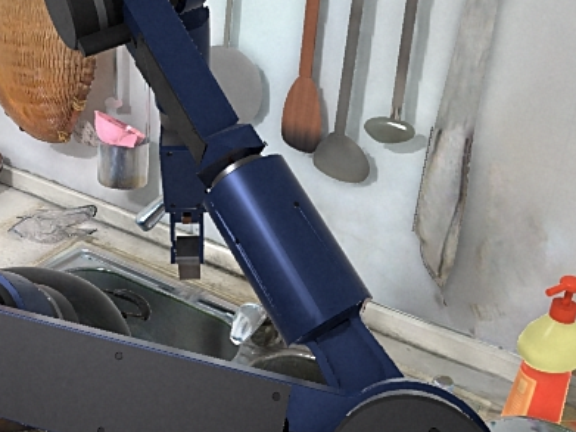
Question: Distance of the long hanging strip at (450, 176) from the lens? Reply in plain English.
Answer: The distance from the camera to the long hanging strip at (450, 176) comes out to 1.112 m.

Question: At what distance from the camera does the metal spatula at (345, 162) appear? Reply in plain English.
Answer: Seen from the camera, the metal spatula at (345, 162) lies at a depth of 1.179 m.

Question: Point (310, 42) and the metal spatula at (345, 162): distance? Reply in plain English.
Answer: Measured in 3D, the distance from point (310, 42) to the metal spatula at (345, 162) is 0.193 m.

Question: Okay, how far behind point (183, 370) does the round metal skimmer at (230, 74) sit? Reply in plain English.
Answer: The distance from the camera to the round metal skimmer at (230, 74) exceeds that to point (183, 370) by 0.850 m.

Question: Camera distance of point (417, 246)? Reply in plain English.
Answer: From where the picture was taken, point (417, 246) is about 1.206 m away.

